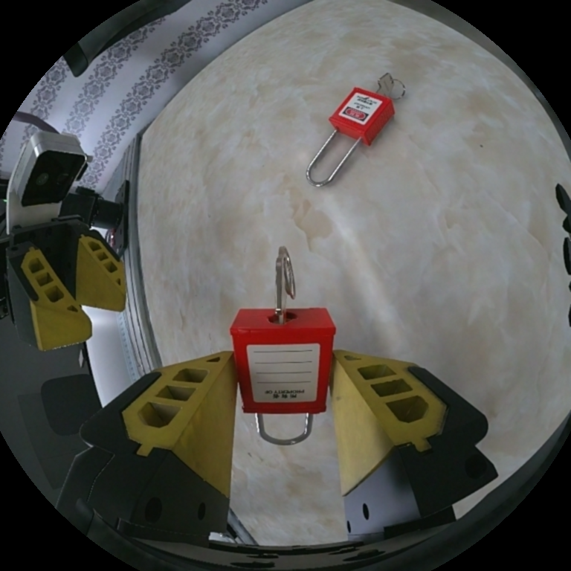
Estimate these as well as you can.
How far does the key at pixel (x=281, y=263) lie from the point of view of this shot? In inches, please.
2.8
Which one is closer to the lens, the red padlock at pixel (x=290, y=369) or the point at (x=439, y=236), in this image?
red padlock at pixel (x=290, y=369)
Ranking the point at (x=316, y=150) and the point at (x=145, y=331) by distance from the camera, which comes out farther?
point at (x=145, y=331)
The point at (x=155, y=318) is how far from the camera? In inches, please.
11.2
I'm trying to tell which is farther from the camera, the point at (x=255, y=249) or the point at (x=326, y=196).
point at (x=255, y=249)
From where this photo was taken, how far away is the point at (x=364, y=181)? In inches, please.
6.1
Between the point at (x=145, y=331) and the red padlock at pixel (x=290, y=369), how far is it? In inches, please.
13.0
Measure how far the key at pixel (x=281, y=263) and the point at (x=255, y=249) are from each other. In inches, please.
5.3
